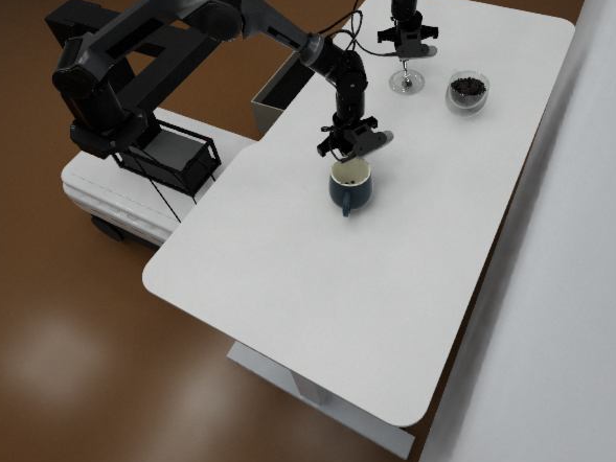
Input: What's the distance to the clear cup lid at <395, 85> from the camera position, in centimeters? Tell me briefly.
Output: 111.2 centimetres.
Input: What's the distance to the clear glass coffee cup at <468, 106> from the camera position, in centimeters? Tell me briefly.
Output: 100.5 centimetres.
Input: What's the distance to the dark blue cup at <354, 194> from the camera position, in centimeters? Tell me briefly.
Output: 88.1 centimetres.
